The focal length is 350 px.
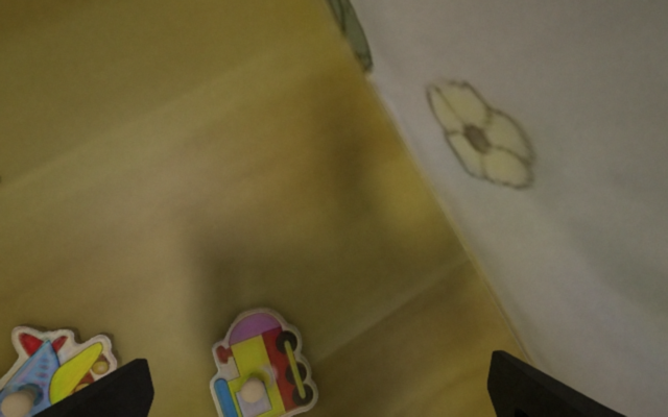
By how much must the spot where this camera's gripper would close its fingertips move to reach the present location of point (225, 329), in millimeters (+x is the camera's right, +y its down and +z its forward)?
(-55, 18, 87)

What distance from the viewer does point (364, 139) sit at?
201mm

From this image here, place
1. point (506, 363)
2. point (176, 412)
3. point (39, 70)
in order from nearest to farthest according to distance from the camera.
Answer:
point (506, 363) < point (39, 70) < point (176, 412)

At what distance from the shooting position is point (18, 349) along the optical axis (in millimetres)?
168

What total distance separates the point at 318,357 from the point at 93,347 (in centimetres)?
11.5

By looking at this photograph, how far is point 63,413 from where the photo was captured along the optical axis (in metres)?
0.071

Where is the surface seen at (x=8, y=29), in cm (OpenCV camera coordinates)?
(-14.9, -8.2, 16.3)

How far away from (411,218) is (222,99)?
0.124 metres

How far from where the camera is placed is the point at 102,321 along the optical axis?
0.178m

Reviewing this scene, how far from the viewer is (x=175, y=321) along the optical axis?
0.608ft

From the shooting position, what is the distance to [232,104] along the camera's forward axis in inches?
7.27

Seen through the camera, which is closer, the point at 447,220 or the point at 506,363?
the point at 506,363

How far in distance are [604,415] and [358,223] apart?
144 millimetres

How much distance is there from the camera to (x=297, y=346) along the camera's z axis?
0.196m

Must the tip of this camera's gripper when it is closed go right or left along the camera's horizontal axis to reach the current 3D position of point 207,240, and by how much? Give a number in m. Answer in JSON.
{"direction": "left", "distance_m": 0.063}

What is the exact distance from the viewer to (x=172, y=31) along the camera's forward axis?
0.177 meters

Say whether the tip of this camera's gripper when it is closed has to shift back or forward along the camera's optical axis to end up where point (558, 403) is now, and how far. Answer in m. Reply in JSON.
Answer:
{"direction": "back", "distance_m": 0.030}

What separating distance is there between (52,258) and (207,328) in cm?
8.2

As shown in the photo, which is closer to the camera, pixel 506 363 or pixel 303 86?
pixel 506 363

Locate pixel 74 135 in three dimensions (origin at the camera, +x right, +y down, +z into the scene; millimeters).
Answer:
(-125, -35, 171)

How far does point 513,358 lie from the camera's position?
0.095 m

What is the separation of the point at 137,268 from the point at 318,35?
0.155 m

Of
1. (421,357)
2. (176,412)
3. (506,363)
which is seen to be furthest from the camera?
(421,357)

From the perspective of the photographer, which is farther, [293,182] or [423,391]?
[423,391]

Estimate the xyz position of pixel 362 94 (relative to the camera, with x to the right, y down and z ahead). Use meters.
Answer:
(0.016, -0.064, 0.199)

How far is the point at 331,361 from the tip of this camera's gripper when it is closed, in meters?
0.109
